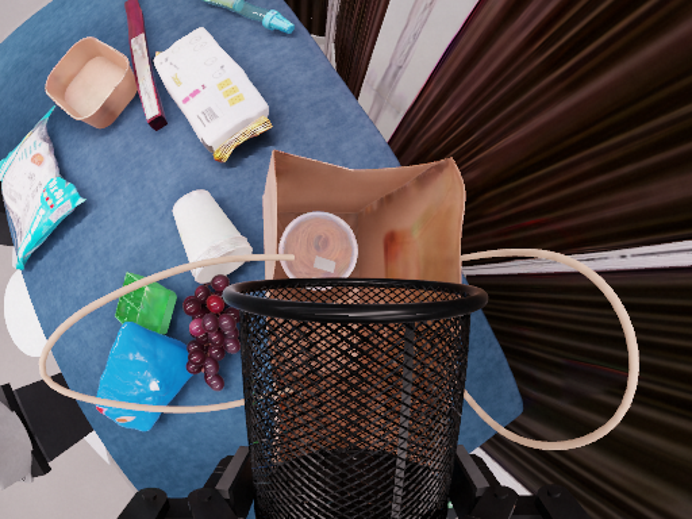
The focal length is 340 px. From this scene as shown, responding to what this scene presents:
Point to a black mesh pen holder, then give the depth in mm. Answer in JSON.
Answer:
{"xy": [399, 488], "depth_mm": 83}

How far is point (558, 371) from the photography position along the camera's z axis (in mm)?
556

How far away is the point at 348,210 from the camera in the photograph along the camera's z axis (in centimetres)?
41.7

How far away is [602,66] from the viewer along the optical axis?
0.28 metres

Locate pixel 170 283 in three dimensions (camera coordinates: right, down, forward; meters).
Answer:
(-0.230, 0.031, 0.406)

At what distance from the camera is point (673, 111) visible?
229 mm

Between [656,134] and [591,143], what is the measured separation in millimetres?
112

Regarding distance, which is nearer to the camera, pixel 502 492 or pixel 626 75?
pixel 502 492

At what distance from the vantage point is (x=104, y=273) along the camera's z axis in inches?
15.49

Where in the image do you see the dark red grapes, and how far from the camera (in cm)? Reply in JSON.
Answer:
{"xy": [216, 345], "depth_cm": 37.6}

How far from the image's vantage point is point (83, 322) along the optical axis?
384 millimetres

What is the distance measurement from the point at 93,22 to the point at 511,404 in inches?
39.36

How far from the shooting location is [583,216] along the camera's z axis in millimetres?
479

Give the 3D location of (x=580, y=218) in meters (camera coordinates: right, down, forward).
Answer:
(0.404, -0.071, 0.487)

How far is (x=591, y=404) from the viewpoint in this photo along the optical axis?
447mm

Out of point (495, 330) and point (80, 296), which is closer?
point (80, 296)

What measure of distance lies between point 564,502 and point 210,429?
44.1 cm

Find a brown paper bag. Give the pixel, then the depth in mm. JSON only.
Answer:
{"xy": [387, 204], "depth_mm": 329}

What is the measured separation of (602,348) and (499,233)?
375 millimetres

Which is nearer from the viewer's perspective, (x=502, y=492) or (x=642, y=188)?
(x=502, y=492)

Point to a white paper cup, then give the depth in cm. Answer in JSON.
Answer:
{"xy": [202, 210], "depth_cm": 36.0}

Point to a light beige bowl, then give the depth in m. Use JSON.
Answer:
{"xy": [93, 76], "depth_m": 0.395}
